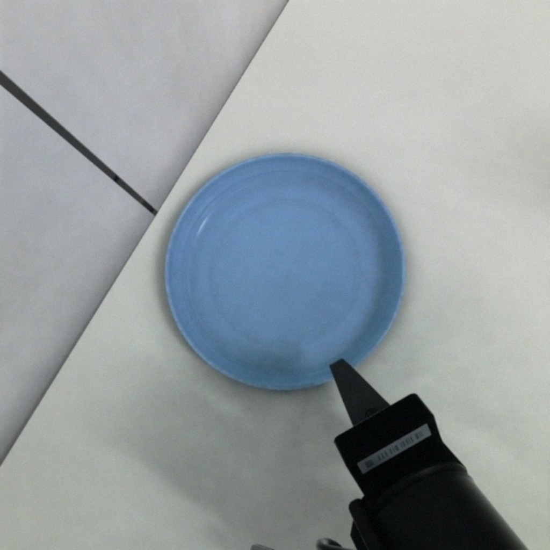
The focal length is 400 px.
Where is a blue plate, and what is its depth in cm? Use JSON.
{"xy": [283, 224], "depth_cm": 35.5}
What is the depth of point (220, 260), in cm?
35.4
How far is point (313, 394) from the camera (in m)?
0.332
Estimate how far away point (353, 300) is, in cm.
33.8
